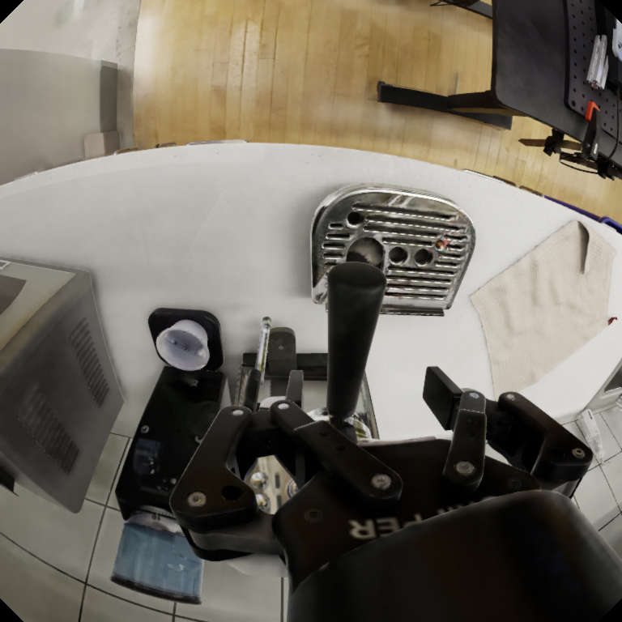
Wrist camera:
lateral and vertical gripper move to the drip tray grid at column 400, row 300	Right by 74 mm, up by 18 mm.
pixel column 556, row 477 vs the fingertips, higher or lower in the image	Lower.
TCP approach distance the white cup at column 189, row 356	212 mm.
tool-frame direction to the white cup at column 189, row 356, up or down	Down.
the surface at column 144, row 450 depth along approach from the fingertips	109 mm.
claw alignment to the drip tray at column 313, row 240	Left by 29 mm, up by 84 mm.
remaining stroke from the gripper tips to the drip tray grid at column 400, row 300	171 mm.
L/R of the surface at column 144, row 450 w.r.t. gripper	Left.
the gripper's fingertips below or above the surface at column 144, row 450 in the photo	Above.
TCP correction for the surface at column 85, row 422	Left by 378 mm, down by 162 mm.
